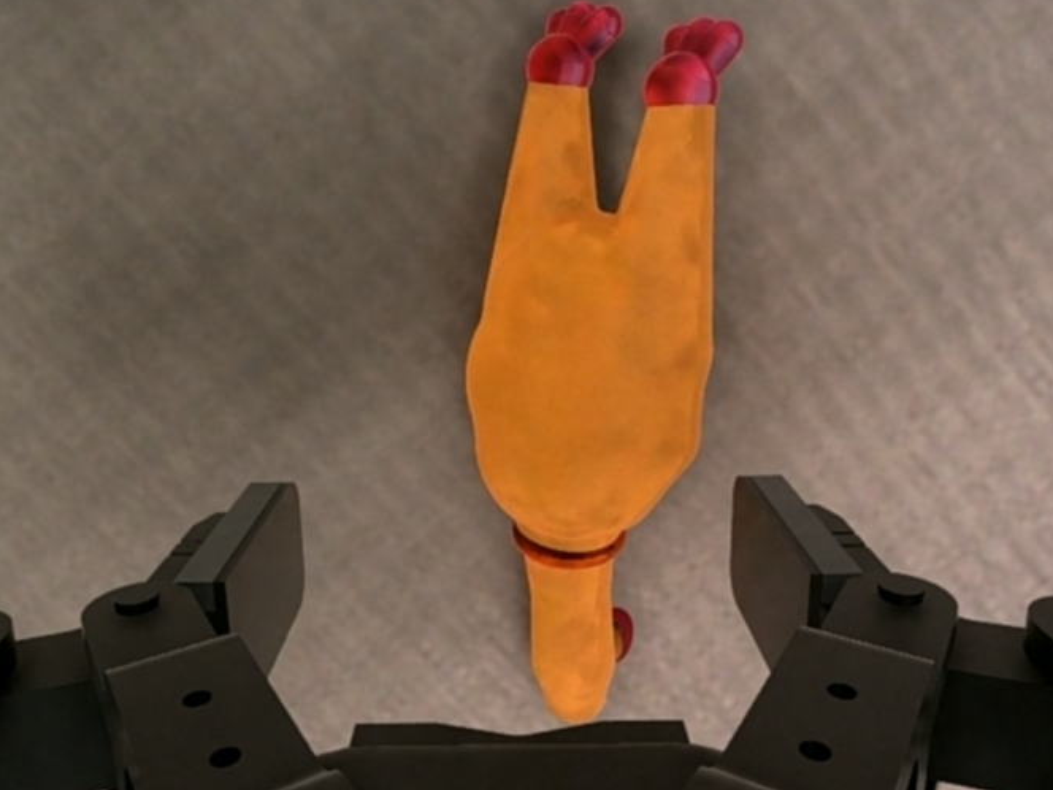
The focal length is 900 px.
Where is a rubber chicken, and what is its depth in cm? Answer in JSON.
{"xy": [638, 349], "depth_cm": 15.3}
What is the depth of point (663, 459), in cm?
16.1
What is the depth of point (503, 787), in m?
0.075
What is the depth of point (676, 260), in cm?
15.2
